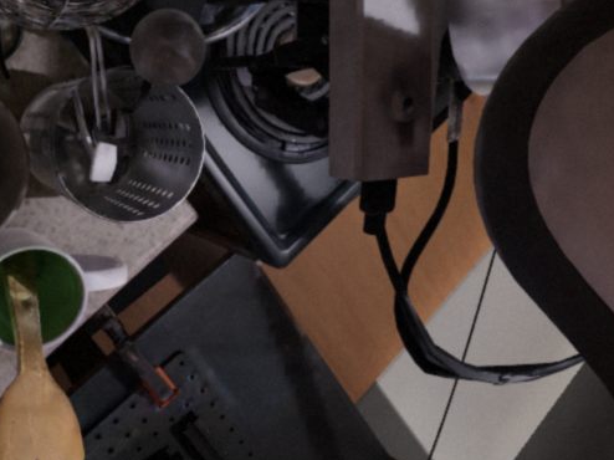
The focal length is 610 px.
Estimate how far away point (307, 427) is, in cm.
88.9
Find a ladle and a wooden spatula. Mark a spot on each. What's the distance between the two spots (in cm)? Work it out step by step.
Ladle: pixel (167, 50), depth ~ 43.2 cm
Wooden spatula: pixel (10, 441), depth ~ 39.2 cm
Difference across the image ~ 27.8 cm
Depth difference = 43.2 - 39.2 = 4.0 cm
Straight-line distance = sqrt(difference across the image**2 + depth difference**2) = sqrt(27.8**2 + 4.0**2) = 28.1 cm
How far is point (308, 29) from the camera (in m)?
0.347
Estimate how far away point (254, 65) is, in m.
0.374
